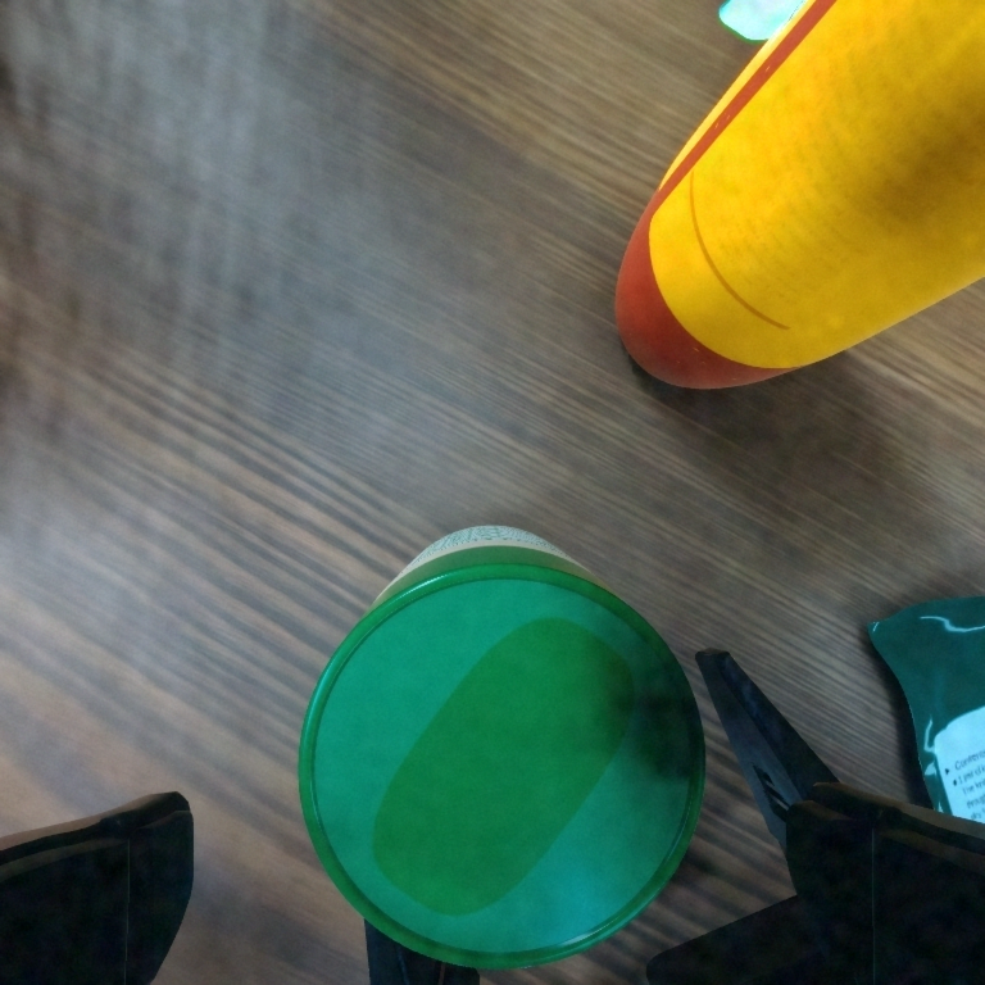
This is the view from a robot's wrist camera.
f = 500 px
1. what depth is pixel <621, 563> at
Tell me briefly.
It's about 168 mm away.
2. Should the hand be moved left or right to match up with pixel <582, 158>? Tell me briefly.
Looks like right.
3. Is pixel <396, 294> to your left, gripper-wise?
Yes.
4. How much further along its pointing direction must the tool tip go to reach the level of pixel <582, 158>? Tell me briefly.
Approximately 102 mm.
5. Pixel <396, 294> — how far ahead of the fingertips along the approach axis? Tell me briefly.
99 mm or so.
6. Where's pixel <621, 563> relative to the claw, left or right? Tell me briefly.
That's right.
